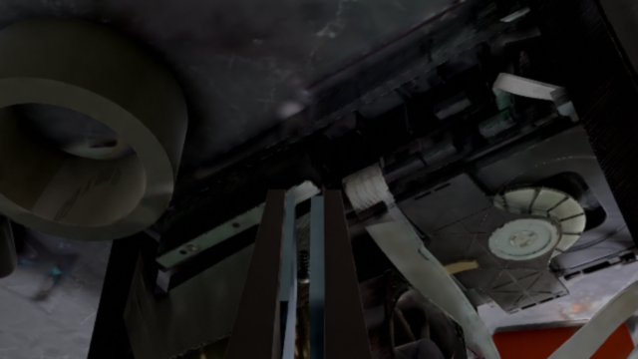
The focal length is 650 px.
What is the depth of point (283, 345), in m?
0.133
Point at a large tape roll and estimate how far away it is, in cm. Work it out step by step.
Position in the image: (122, 204)
Edges: (93, 23), (93, 241)
Size in the image = 241 - 23 = 218 px
Physical size ≈ 12.6 cm
Depth = focal length · physical size / size in the image = 650 · 12.6 / 218 = 37.6 cm
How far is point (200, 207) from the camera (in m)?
0.406
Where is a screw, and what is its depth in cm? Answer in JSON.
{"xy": [304, 278], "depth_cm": 16.7}
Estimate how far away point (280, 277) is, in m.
0.139
